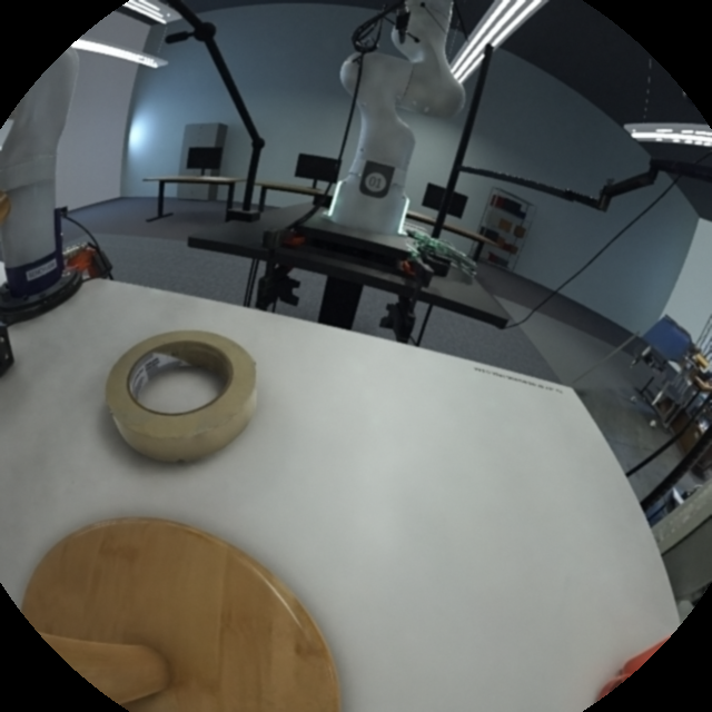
Looking at this photo, what's the depth of the spot at (255, 663) in metres?
0.066 m
Next, the distance between the spot at (76, 432) and the spot at (441, 66). I need it in metres.
0.730 m
What distance separates the spot at (462, 308) from the spot at (238, 501) in metres?
0.430 m
At what distance from the camera does the spot at (238, 501) appear in metres?
0.144 m
how far is it the spot at (255, 663) to the spot at (323, 427)
I need it in metres.
0.162 m
Is it the case that the spot at (76, 432) is closer to the camera than the spot at (441, 66)?
Yes
Need to know the nearer one: the spot at (323, 427) or the spot at (462, 308).
The spot at (323, 427)
